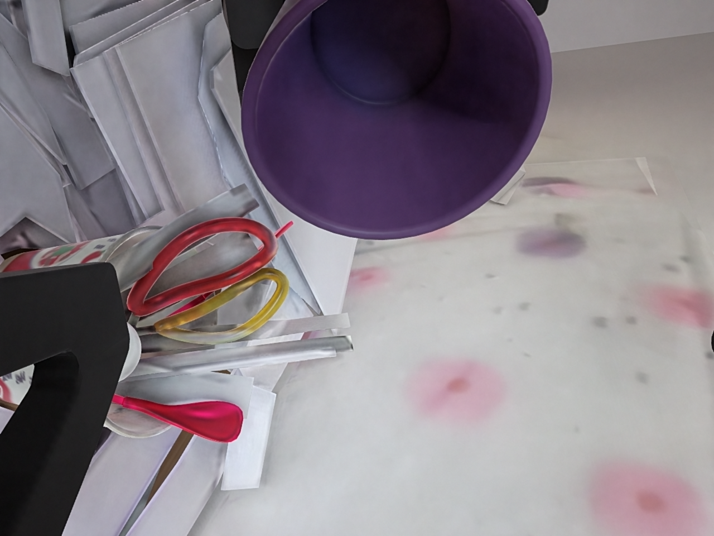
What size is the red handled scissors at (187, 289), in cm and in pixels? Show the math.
Actual span ≈ 9.2 cm
Endpoints: (127, 306), (269, 267)
Span in pixels = √((269 - 127)² + (306 - 267)²) = 147 px
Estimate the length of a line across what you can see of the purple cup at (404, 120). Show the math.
Actual span ≈ 6.6 cm
Endpoints: (240, 120), (545, 120)
Span in pixels = 545 - 240 = 305 px
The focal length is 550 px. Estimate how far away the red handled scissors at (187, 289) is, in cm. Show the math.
Depth = focal length · actual span / span in pixels = 550 · 9.2 / 147 = 34.4 cm
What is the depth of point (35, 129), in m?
0.333
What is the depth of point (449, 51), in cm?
16.4
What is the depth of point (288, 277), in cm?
55.2
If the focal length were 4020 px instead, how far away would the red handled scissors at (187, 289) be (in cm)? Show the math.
Depth = focal length · actual span / span in pixels = 4020 · 9.2 / 147 = 251.6 cm
